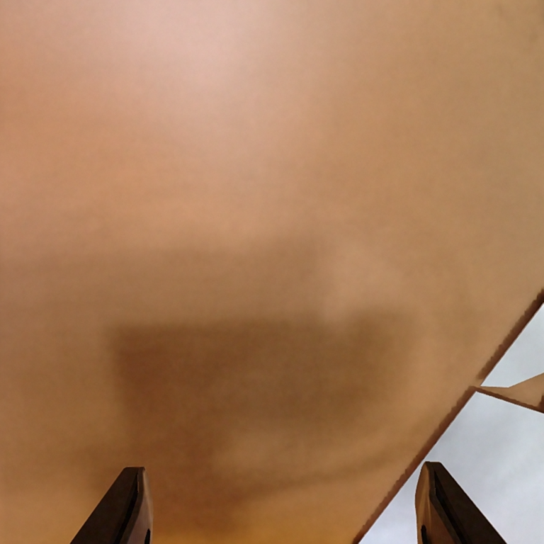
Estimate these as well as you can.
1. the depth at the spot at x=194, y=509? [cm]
Around 22.7 centimeters.
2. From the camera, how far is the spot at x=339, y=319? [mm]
Around 196 millimeters.
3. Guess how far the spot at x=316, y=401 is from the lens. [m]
Around 0.212 meters.
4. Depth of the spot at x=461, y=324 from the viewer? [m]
Around 0.208 meters.
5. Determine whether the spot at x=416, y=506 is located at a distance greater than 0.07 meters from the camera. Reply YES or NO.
YES.
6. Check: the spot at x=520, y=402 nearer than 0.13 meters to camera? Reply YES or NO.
NO.
